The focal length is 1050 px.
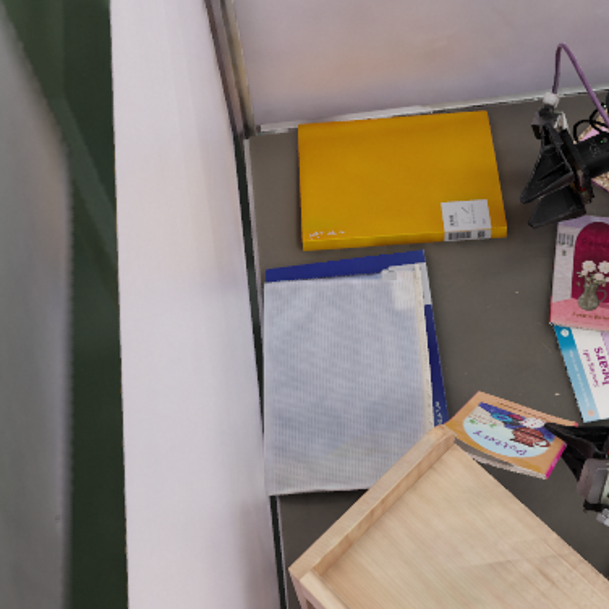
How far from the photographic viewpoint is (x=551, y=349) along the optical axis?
4.956 feet

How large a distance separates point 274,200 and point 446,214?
272 millimetres

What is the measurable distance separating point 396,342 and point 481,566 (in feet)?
1.94

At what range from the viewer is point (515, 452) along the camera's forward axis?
1192mm

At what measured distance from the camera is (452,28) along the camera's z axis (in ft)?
5.35

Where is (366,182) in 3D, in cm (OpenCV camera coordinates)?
(9.8, -19.3, 164.9)

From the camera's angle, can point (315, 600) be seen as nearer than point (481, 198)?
Yes

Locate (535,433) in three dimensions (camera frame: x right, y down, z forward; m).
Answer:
(0.278, 0.155, 1.264)

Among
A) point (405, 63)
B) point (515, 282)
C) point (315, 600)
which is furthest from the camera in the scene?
point (405, 63)

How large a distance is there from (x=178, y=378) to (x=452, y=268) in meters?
0.92

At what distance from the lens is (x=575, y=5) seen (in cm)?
161.3

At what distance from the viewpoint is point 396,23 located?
5.272 feet

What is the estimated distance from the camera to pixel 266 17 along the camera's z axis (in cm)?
156.5

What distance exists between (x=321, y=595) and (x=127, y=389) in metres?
0.43

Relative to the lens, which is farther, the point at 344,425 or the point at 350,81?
the point at 350,81

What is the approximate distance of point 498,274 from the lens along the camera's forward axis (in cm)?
157.3

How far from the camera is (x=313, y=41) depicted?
1623 mm
